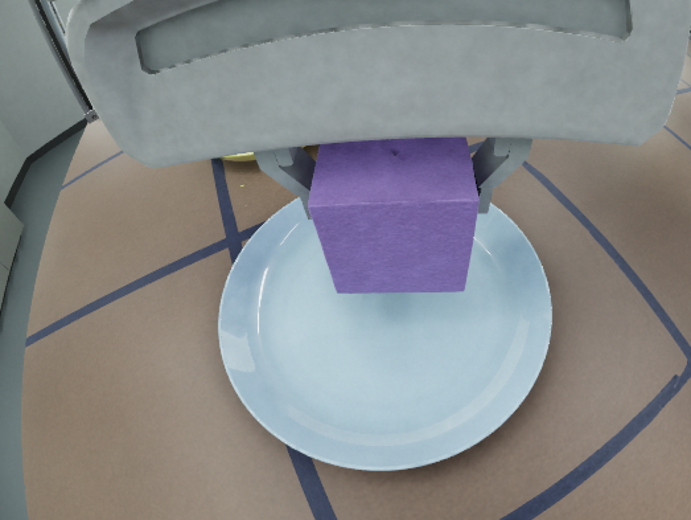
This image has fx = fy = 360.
The spot at pixel (587, 458) and the spot at pixel (190, 33): which is further from the camera? The spot at pixel (587, 458).
Tell me the distance from the camera to the spot at pixel (382, 462). Approx. 0.137 meters.
Q: distance between the spot at pixel (105, 236) and the spot at pixel (382, 462)? Approx. 0.309 meters.
For this image, is the camera closer to the spot at pixel (189, 28) or not, when compared with the spot at pixel (626, 170)? Yes.
Depth reading at the spot at pixel (214, 95)? Approx. 0.097 meters.
Camera distance of the spot at pixel (105, 236)? Approx. 0.288 meters.
